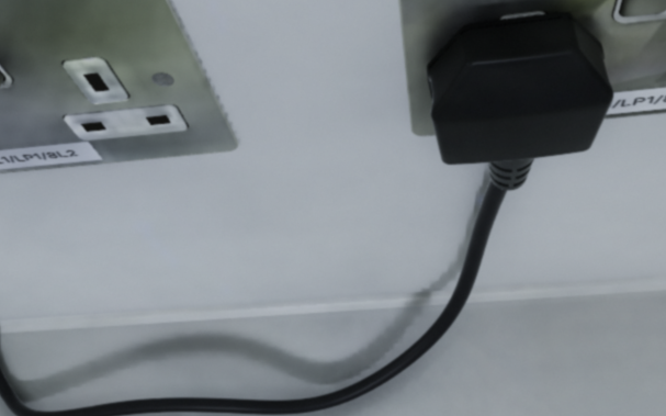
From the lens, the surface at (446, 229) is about 317 mm away.
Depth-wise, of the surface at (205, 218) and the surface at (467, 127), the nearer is the surface at (467, 127).
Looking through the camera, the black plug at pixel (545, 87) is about 194 mm away.
